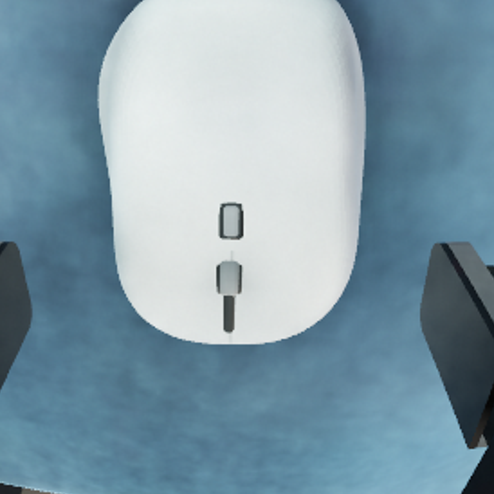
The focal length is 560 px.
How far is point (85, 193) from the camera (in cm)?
14.5
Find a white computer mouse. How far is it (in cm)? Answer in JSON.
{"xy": [226, 123], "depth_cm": 10.1}
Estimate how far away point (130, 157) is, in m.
0.107
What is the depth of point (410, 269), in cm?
15.6
